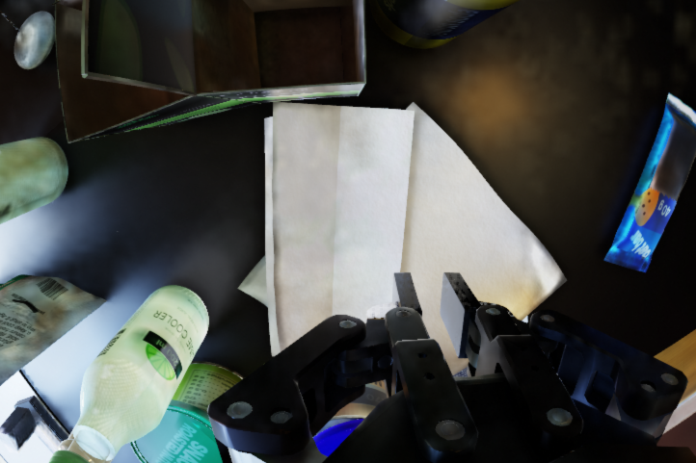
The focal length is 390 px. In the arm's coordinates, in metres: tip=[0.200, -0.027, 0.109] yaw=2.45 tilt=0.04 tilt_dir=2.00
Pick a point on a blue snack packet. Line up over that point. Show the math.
Blue snack packet: pixel (681, 144)
Spot straight below the gripper: (402, 241)
Error right in the picture ≈ 0.209 m
Error up in the picture ≈ 0.080 m
Picture right, in the arm's axes = (cos(yaw), sin(yaw)) = (cos(2.45), sin(2.45)) = (-0.770, 0.638)
Picture up, in the arm's axes = (-sin(yaw), cos(yaw)) = (-0.638, -0.770)
Move = error right × picture right + error up × picture up = 0.209 × (-0.770, 0.638) + 0.080 × (-0.638, -0.770) = (-0.212, 0.072) m
Goal = tip + move = (0.200, -0.027) + (-0.212, 0.072) = (-0.012, 0.045) m
Length of the move = √((-0.212)² + 0.072²) = 0.224 m
Lined up before moving (within 0.02 m)? 0.224 ≥ 0.02, so no
